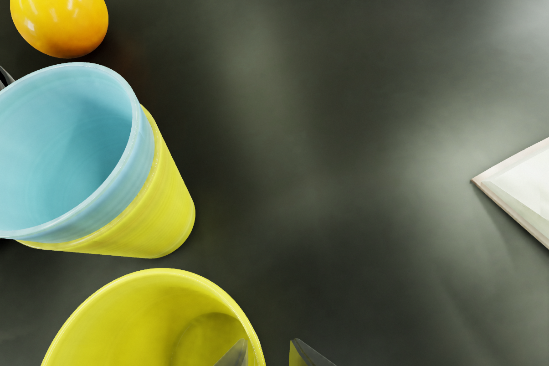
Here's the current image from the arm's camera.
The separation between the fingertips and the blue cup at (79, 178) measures 14.3 cm.
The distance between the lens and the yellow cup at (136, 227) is 13.0 cm.
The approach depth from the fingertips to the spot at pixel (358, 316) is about 5.5 cm.
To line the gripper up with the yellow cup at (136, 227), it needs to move 5.7 cm to the left.
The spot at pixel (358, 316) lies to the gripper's right.
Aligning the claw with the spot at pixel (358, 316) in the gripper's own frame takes 5.3 cm to the right and 4.7 cm down.
